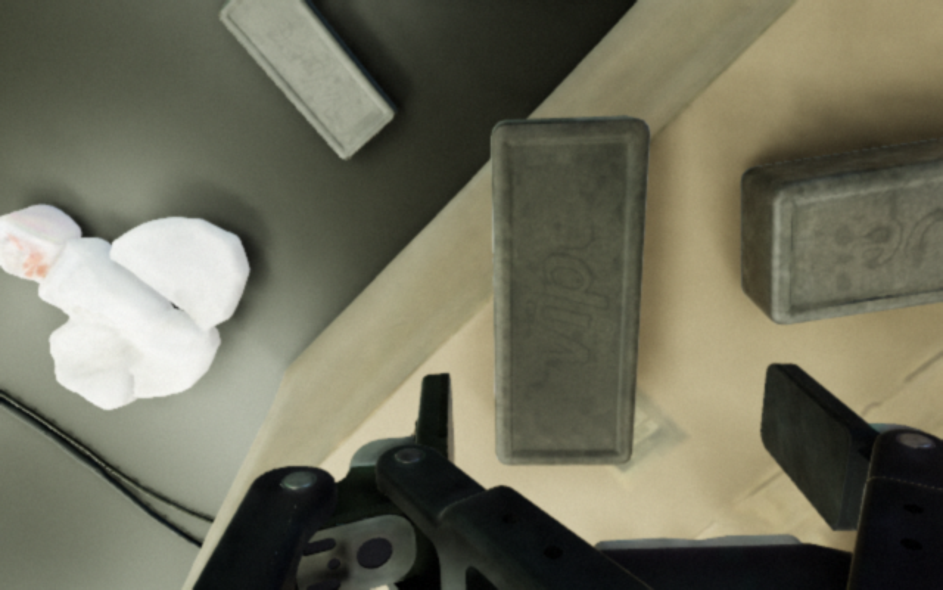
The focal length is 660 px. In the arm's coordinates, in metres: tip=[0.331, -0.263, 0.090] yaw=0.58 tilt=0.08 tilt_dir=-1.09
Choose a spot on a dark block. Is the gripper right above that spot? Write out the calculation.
Dark block: at (550, 341)
Spot straight below the gripper: (569, 301)
Gap right in the picture ≈ -0.006 m
Gap up in the picture ≈ -0.015 m
Picture right, in the arm's axes = (cos(yaw), sin(yaw)) = (cos(0.58), sin(0.58)) = (0.836, 0.548)
Picture up, in the arm's axes = (-sin(yaw), cos(yaw)) = (-0.548, 0.836)
Move = gap right × picture right + gap up × picture up = -0.006 × (0.836, 0.548) + (-0.015) × (-0.548, 0.836) = (0.003, -0.016) m
Goal = tip + move = (0.331, -0.263) + (0.003, -0.016) = (0.334, -0.279) m
Distance to move = √(0.003² + (-0.016)²) = 0.016 m
Lined up (within 0.02 m)? 0.016 < 0.02, so yes
